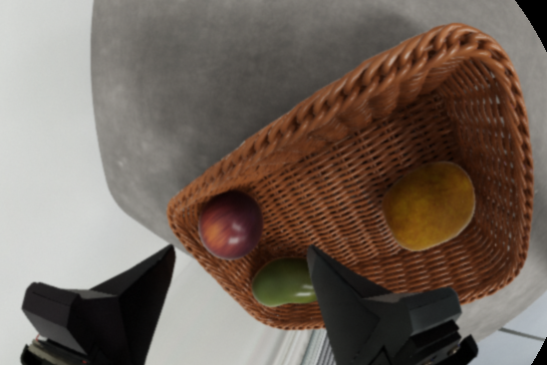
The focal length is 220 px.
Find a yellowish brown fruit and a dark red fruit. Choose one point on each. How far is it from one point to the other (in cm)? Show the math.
Yellowish brown fruit: pixel (427, 222), depth ≈ 10.7 cm
Dark red fruit: pixel (242, 231), depth ≈ 18.1 cm
Offset across the image ≈ 11.6 cm
Depth offset = 18.1 - 10.7 = 7.4 cm
Distance = sqrt(offset across the image^2 + depth offset^2) = sqrt(11.6^2 + 7.4^2) = 13.8 cm
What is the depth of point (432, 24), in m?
0.087
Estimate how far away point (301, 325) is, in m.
0.215
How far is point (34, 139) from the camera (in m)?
0.204
